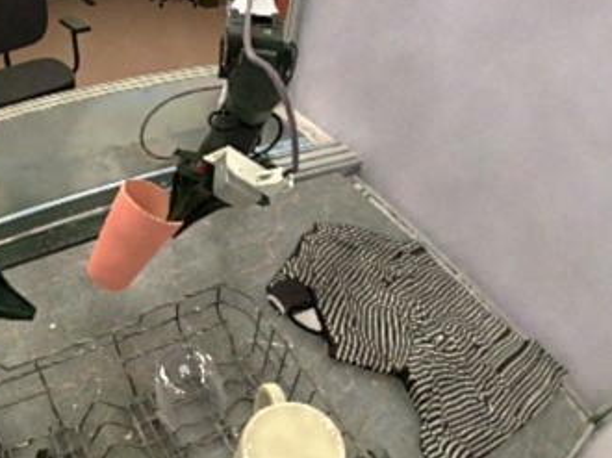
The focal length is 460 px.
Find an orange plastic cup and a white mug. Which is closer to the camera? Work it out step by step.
Orange plastic cup: pixel (130, 219), depth ≈ 50.7 cm
White mug: pixel (305, 442), depth ≈ 41.6 cm
Compare the depths: 41.6 < 50.7
Answer: white mug
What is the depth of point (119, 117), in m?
1.016
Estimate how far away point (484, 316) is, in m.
0.711
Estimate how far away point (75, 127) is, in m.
0.977
